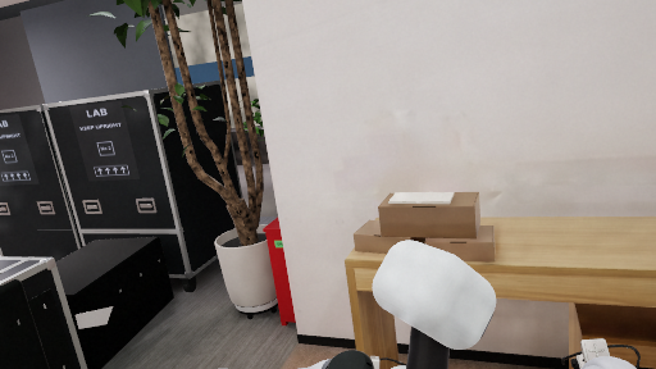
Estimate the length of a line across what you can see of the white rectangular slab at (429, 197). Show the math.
Actual size ≈ 18.4 cm
Edges: (391, 197), (452, 197)
Size in the image = 452 − 391 = 61 px
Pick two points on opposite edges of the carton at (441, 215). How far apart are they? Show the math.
Actual size ≈ 29.3 cm
Edges: (379, 215), (480, 215)
Size in the image = 480 − 379 = 101 px
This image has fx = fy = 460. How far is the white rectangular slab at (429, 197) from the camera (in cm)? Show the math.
Depth = focal length × actual size ÷ size in the image = 460 × 18.4 ÷ 61 = 138.8 cm
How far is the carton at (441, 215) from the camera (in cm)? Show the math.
Depth = focal length × actual size ÷ size in the image = 460 × 29.3 ÷ 101 = 133.4 cm
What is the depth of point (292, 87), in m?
2.040
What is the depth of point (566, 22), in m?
1.624
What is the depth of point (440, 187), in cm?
194.1
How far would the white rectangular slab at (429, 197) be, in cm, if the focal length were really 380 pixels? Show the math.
Depth = focal length × actual size ÷ size in the image = 380 × 18.4 ÷ 61 = 114.6 cm
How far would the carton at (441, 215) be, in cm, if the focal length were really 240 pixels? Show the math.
Depth = focal length × actual size ÷ size in the image = 240 × 29.3 ÷ 101 = 69.6 cm
